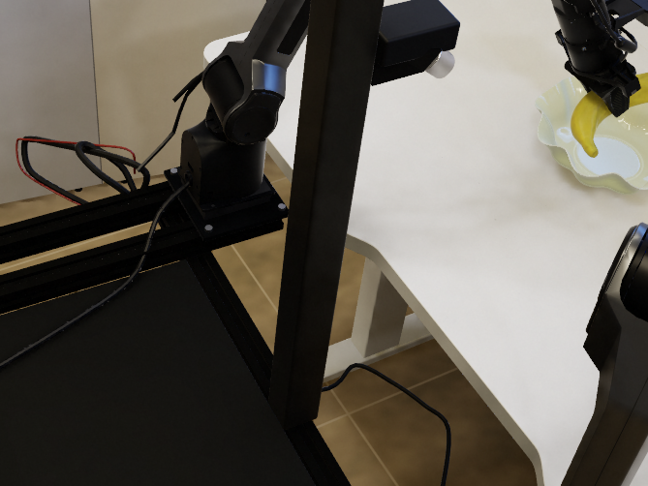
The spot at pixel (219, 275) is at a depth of 4.4 feet.
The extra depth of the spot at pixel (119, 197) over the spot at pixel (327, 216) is 1.3 feet.
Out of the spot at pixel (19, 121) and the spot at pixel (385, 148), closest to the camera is the spot at pixel (385, 148).
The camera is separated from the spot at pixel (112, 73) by 7.4 feet.
